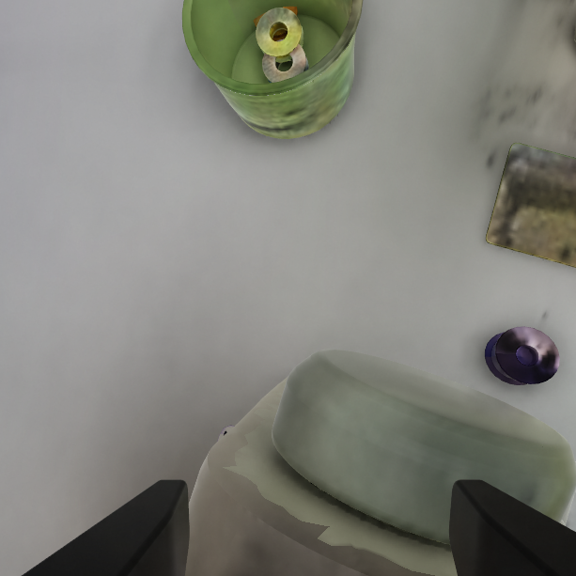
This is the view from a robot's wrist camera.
(1) depth from camera for the pale green rounded block at pixel (351, 426)
Tell me briefly.
Solution: 150 millimetres, roughly.
(2) The spot at (272, 474) is how far from the camera? Tell me briefly.
Solution: Approximately 164 millimetres.
(3) Tell me the distance from the viewpoint to the spot at (435, 139). Tell me briefly.
Solution: Close to 340 millimetres.
(4) If you measured from the camera, would the spot at (118, 145) or the spot at (224, 574) be closer? Tell me briefly.
Solution: It's the spot at (224, 574).
(5) Estimate the real-world distance between the pale green rounded block at pixel (351, 426) and the spot at (238, 52). Tell me briefly.
Solution: roughly 259 millimetres
